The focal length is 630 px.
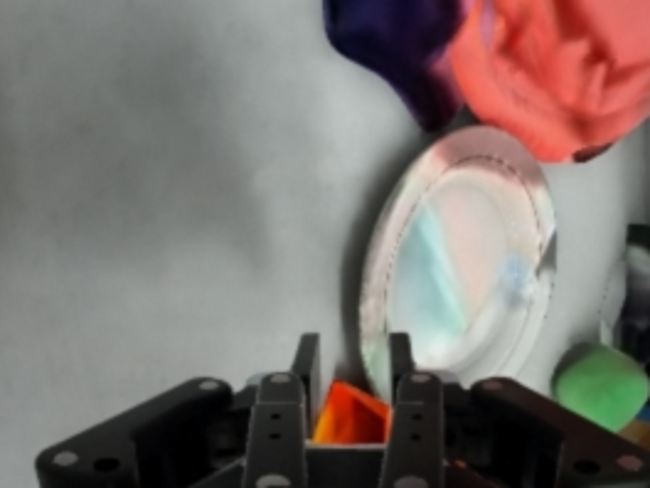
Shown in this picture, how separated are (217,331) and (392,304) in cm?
9.0

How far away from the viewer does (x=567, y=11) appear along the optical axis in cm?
30.1

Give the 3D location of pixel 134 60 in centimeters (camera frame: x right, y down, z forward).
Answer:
(-6.4, -6.0, 19.5)

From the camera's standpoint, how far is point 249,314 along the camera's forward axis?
24.2cm

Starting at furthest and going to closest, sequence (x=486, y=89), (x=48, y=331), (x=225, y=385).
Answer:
(x=486, y=89), (x=48, y=331), (x=225, y=385)

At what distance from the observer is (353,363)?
28.2 cm

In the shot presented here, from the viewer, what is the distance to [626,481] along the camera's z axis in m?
0.108

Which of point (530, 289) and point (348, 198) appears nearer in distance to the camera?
point (348, 198)

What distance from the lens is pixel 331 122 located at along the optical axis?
0.252 m

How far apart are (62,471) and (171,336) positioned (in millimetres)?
106

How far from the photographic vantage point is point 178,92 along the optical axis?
207mm

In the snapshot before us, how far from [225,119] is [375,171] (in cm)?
7.9

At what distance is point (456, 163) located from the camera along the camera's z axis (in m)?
0.283

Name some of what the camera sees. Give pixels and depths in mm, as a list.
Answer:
- green toy (584, 380): 389 mm

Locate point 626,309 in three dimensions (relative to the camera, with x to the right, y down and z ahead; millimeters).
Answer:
(242, 56, 465)

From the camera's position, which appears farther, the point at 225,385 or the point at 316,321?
the point at 316,321

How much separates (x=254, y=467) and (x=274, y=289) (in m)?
0.135

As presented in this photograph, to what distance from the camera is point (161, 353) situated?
0.219 meters
